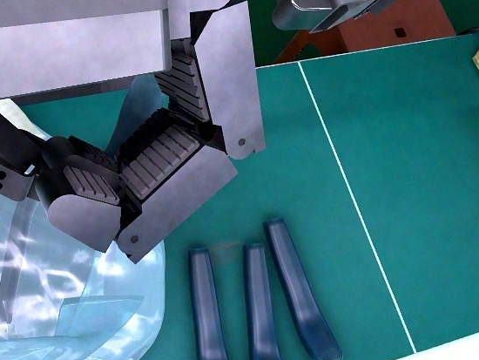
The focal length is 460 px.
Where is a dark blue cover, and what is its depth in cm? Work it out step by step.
Pixel: (285, 247)
Edges: (285, 299), (310, 288)
Span in pixels = √((310 - 285)² + (299 - 288)²) = 27 px
Actual span ≈ 2.3 cm
Depth = focal length · actual span / span in pixels = 460 · 2.3 / 27 = 39.2 cm
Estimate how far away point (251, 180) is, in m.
0.420
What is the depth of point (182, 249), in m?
0.390
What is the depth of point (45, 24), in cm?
11.1
